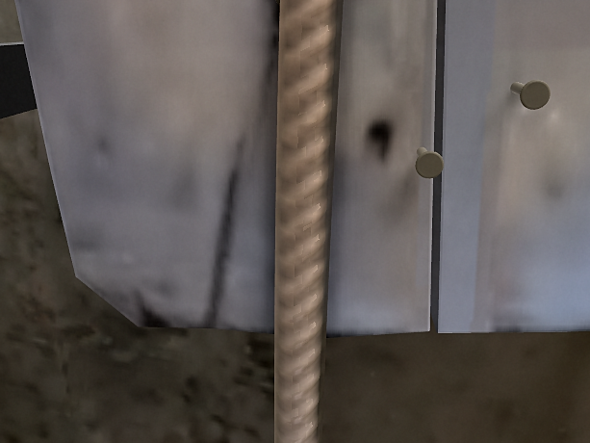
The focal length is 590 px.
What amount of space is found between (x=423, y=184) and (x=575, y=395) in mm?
701

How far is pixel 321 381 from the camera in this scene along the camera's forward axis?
160mm

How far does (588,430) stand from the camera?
746 mm

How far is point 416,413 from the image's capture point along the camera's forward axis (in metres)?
0.762

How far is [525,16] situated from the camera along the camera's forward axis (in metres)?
0.137

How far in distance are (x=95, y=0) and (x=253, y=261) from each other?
0.075m

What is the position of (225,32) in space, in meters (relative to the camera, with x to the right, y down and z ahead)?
(-0.016, -0.045, 0.142)

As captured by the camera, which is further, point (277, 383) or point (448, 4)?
point (277, 383)

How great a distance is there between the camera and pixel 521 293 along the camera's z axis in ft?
0.519

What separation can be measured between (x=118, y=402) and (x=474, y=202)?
0.746m

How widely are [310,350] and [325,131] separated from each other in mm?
56

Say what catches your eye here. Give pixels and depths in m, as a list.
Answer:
- long ribbed rod (296,58): 0.126 m

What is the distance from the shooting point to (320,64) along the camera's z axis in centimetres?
12.7

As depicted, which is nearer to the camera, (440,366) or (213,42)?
(213,42)

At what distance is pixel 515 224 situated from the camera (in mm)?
152

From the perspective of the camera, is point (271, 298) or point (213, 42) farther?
point (271, 298)

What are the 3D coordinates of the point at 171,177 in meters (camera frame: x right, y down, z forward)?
(-0.032, -0.011, 0.154)

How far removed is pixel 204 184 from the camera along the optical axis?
6.07 inches
